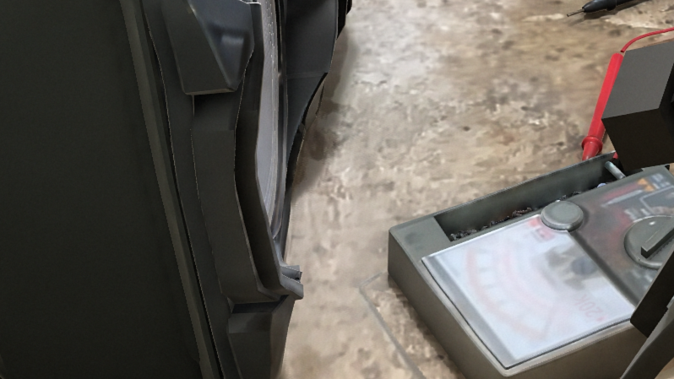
depth reading for the black test probe at [607, 0]: 114.5 cm
the spot at [153, 5]/the spot at [340, 112] closer to camera: The spot at [153, 5]
the spot at [25, 1] depth estimate: 75.9 cm
measured depth of the spot at [7, 158]: 81.0 cm
the spot at [207, 136] camera distance: 78.1 cm
distance camera to the spot at [214, 131]: 77.9 cm
the spot at [78, 341] depth value: 87.8 cm
measured distance the spot at [153, 5] to the black test probe at [607, 0]: 46.5 cm
